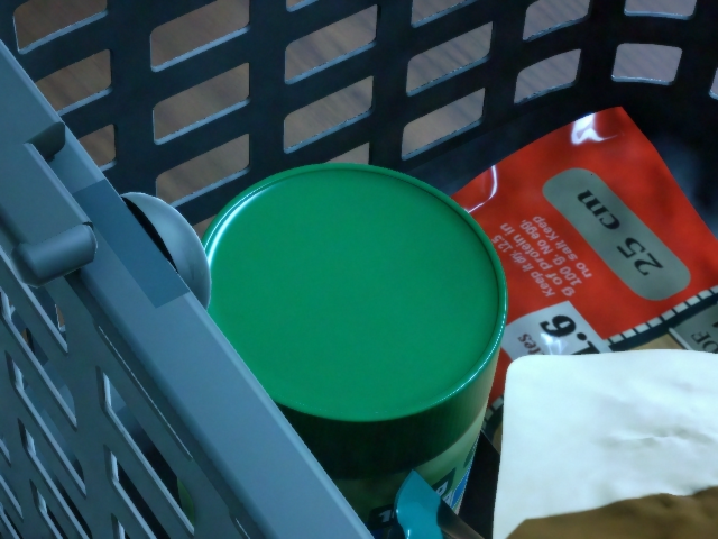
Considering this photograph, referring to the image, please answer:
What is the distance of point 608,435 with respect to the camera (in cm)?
43.6

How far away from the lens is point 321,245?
0.494 m

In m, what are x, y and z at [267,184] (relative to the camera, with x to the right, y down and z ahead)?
(-0.019, -0.018, 0.501)

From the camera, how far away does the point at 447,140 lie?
0.594 m

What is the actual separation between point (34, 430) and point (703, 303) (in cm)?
21.4

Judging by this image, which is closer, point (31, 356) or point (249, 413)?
point (249, 413)

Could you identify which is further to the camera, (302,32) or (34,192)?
(302,32)

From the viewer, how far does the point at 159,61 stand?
2.173 ft

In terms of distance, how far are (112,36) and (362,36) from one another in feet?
0.622

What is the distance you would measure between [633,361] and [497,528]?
0.048 meters

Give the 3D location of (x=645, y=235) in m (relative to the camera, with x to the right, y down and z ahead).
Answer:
(0.070, -0.008, 0.581)

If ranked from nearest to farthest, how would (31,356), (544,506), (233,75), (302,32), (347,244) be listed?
(31,356) → (544,506) → (347,244) → (302,32) → (233,75)

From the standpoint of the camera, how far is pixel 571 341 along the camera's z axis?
1.815 feet

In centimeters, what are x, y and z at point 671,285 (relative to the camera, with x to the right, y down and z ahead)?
(7.5, 0.4, 57.1)

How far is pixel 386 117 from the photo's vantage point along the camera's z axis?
1.877 ft

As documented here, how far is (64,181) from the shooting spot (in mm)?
293

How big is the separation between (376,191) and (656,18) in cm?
12.6

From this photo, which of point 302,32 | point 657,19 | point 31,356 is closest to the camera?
point 31,356

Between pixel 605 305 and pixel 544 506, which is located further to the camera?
pixel 605 305

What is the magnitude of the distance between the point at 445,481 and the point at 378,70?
0.350 feet

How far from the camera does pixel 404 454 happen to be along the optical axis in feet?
1.582

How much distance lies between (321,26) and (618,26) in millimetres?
97

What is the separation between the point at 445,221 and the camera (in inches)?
19.70
